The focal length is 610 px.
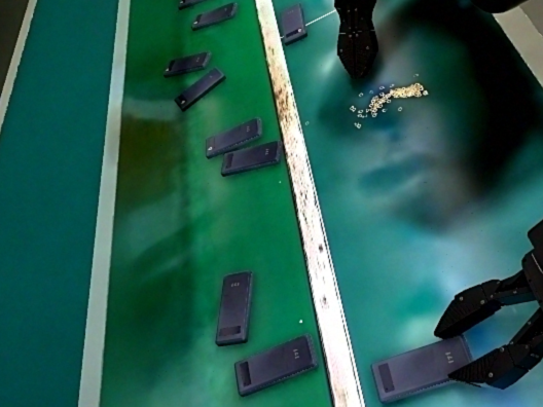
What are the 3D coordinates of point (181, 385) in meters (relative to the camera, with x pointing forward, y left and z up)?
(0.844, 0.126, -0.255)

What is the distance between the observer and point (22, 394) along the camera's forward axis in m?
0.969

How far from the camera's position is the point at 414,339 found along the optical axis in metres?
0.732

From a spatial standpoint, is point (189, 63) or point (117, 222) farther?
point (189, 63)

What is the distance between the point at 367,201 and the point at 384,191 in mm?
28

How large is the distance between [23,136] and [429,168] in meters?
1.048

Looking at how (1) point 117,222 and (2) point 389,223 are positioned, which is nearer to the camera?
(2) point 389,223

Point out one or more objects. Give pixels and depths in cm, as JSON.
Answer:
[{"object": "rectangular slab", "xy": [234, 140], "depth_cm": 108.9}]

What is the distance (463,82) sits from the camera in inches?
36.98

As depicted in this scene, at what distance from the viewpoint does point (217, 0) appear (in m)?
1.448

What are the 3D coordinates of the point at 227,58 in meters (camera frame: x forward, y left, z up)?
(1.281, 0.092, 0.307)

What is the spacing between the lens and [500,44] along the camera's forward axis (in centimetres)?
95.2

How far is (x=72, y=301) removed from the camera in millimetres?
1045

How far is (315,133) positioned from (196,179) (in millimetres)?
232

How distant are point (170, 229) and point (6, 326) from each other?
355 mm

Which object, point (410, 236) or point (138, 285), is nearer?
point (410, 236)

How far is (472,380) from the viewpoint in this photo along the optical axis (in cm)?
62.9

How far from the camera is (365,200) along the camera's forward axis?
0.889 meters
